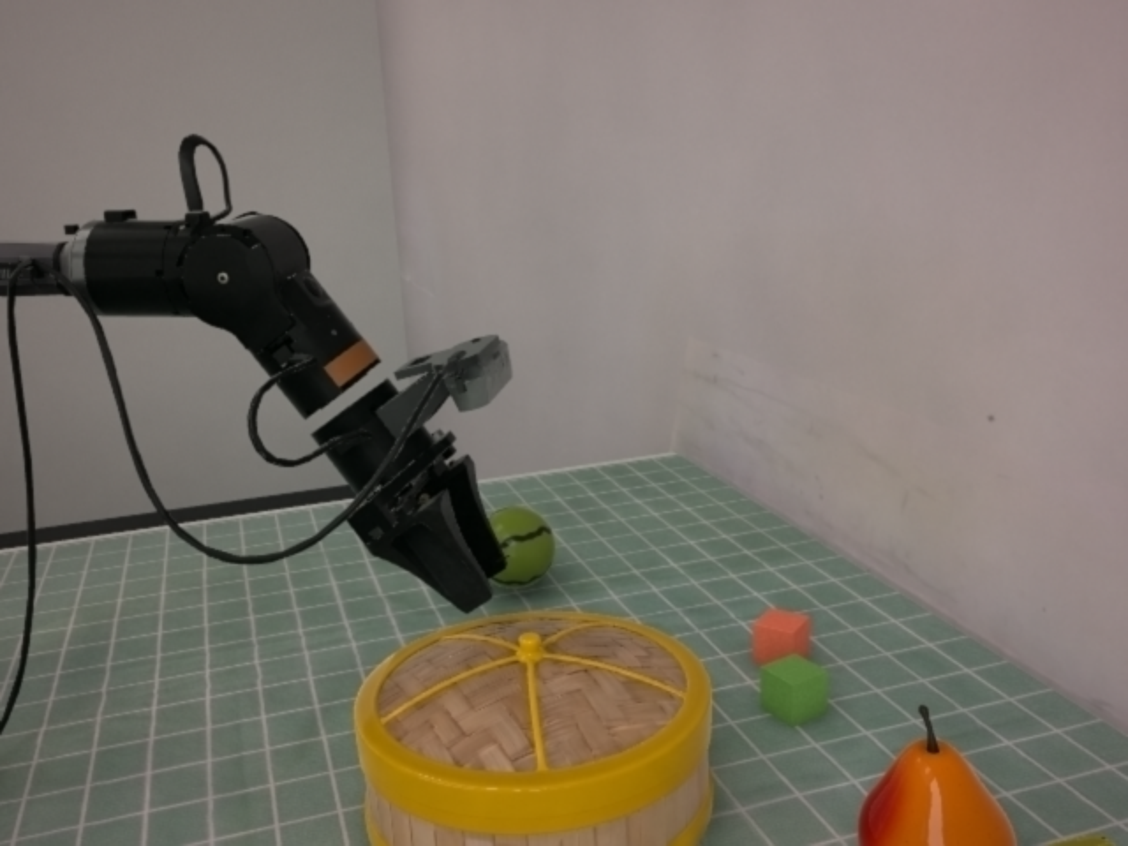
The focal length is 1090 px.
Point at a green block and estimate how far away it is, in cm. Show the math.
Pixel: (794, 702)
Edges: (794, 654), (794, 727)
Span in the image = 727 - 654 = 73 px
Physical span ≈ 5.4 cm
Distance = focal length * physical span / span in the image = 1090 * 5.4 / 73 = 80.6 cm
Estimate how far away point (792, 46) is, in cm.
104.0
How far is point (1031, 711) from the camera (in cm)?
76.2
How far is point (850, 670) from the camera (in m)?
0.832
